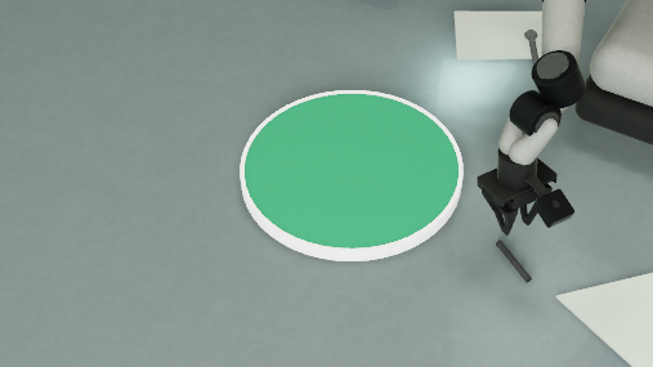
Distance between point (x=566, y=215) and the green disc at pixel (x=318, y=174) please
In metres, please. 0.46m
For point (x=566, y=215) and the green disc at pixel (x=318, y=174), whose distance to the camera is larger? the green disc at pixel (x=318, y=174)
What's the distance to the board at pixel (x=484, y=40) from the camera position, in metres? 2.06m
